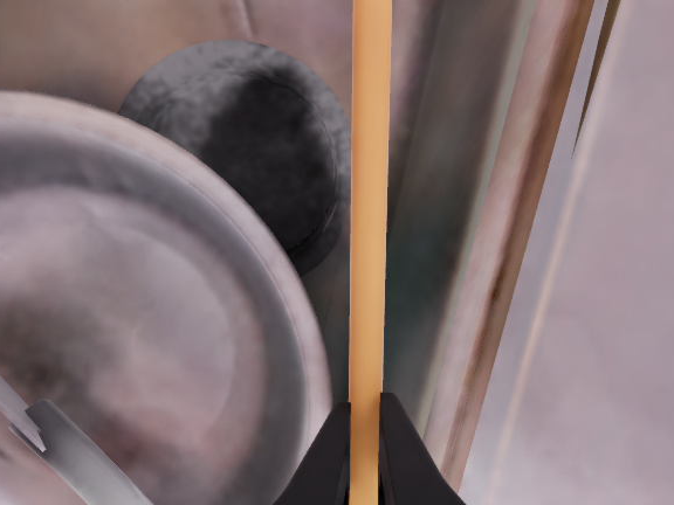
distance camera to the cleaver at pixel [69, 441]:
33.9 cm.
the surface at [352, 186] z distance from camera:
10.0 cm.
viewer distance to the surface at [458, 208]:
17.3 cm.
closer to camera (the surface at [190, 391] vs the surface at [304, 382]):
The surface at [304, 382].
